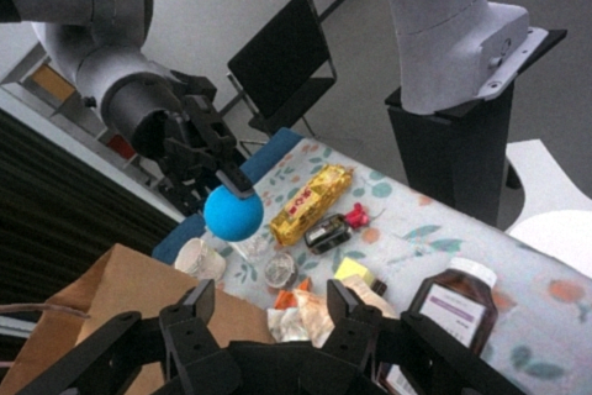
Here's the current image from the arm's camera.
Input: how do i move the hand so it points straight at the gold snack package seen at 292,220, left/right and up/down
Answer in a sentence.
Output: Adjust 3.9 centimetres to the right and 1.8 centimetres up.
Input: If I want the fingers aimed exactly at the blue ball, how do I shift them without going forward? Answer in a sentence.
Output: The offset is 3.9 centimetres to the left and 4.6 centimetres up.
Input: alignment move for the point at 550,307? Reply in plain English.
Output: Needs 26.5 centimetres to the right and 4.2 centimetres down to point at the point at 550,307.
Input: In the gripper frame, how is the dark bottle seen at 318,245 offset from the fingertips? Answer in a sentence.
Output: Measured from the fingertips in the gripper's frame, the dark bottle seen at 318,245 lies 7.6 centimetres to the right, 1.7 centimetres down and 21.4 centimetres forward.
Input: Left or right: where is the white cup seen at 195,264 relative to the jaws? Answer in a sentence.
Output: That's left.
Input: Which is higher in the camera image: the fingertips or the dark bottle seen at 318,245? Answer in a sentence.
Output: In the camera image, the dark bottle seen at 318,245 appears higher than the fingertips.
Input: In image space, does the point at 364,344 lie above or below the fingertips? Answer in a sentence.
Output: In the photo, the point at 364,344 is below the fingertips.
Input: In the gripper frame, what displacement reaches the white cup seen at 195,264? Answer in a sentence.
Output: The TCP reaches the white cup seen at 195,264 after a tool-frame translation of 14.4 centimetres to the left, 6.9 centimetres down and 27.9 centimetres forward.
